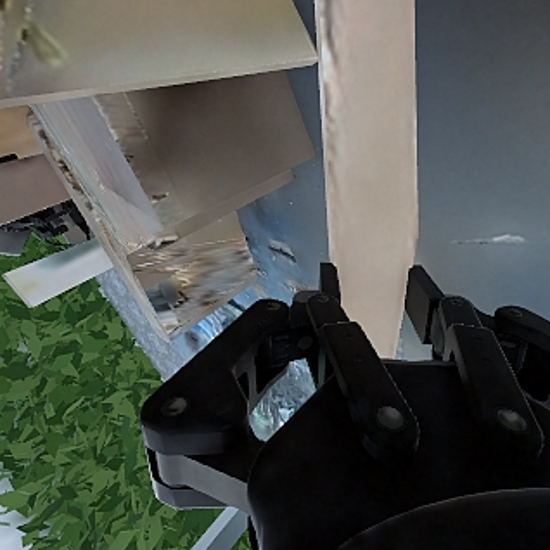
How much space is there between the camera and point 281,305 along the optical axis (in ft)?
0.398

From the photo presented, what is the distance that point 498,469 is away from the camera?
6.5 centimetres

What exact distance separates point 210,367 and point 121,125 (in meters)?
0.188

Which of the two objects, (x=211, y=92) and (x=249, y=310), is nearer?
(x=249, y=310)

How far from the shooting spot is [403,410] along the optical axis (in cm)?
7.2

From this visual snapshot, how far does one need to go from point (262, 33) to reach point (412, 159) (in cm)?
16.7

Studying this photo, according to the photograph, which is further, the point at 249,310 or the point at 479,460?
the point at 249,310

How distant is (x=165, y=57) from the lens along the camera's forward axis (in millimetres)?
199

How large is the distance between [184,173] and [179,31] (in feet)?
0.300

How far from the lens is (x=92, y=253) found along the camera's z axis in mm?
498

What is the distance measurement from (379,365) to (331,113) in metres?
0.103

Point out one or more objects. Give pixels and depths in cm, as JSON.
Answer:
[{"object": "pinkish board", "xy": [40, 180], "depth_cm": 45.2}, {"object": "long narrow lath", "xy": [381, 260], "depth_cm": 15.4}, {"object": "yellow board", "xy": [208, 4], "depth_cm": 20.0}]

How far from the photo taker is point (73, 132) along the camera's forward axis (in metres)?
0.279

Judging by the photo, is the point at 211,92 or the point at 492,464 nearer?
the point at 492,464

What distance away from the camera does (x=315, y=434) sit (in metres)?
0.075

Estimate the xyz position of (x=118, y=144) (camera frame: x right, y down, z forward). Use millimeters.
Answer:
(-98, -88, 212)

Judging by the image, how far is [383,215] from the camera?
5.67 inches

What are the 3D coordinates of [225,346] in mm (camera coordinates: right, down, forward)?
(-13, 19, 101)
